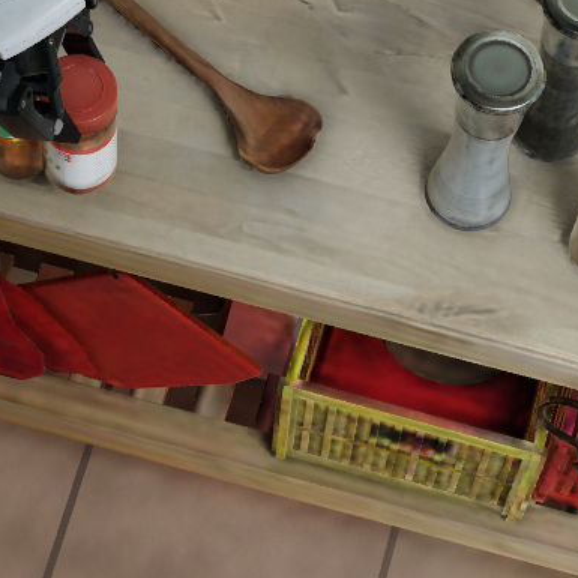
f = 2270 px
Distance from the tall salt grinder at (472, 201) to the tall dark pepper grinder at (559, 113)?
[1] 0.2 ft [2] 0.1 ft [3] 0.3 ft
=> 3
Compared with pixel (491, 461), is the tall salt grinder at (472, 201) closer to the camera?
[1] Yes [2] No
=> 1
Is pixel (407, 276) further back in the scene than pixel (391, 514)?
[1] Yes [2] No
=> 2
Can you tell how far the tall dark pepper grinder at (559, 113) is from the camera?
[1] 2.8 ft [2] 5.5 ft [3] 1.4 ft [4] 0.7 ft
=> 2
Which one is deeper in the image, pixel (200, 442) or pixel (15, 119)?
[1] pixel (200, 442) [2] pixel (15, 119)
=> 1
